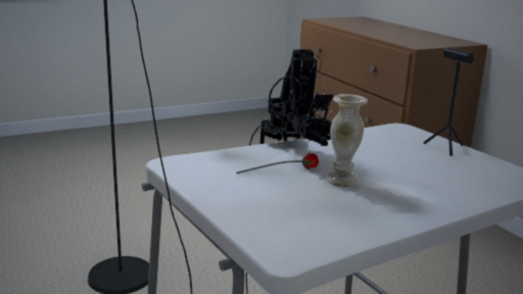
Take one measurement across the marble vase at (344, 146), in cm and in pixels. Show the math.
Real span ≈ 20.8 cm
Endpoints: (340, 186), (350, 94)
Span in pixels = √((350 − 340)² + (186 − 94)²) = 93 px
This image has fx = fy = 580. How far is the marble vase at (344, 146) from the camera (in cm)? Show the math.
Distance from the camera = focal length × real span / span in pixels = 580 × 20.8 / 93 = 129.7 cm
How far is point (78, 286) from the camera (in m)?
2.270
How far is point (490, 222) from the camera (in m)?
1.243
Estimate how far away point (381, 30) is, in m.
3.101
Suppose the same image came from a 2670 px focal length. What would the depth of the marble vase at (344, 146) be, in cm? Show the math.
Distance from the camera = focal length × real span / span in pixels = 2670 × 20.8 / 93 = 597.2 cm
